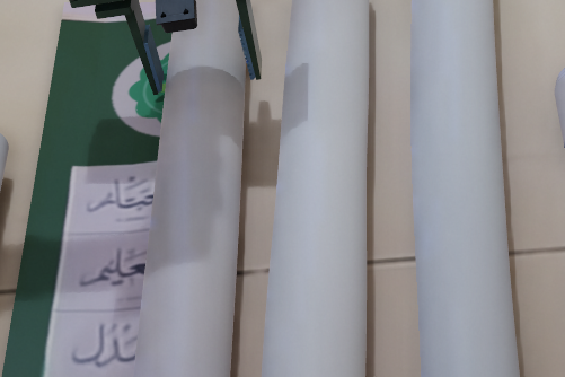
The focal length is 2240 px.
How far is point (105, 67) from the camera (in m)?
1.687
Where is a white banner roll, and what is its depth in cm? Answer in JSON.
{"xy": [316, 287], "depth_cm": 141.5}
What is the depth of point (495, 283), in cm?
141.0
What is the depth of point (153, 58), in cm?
161.5
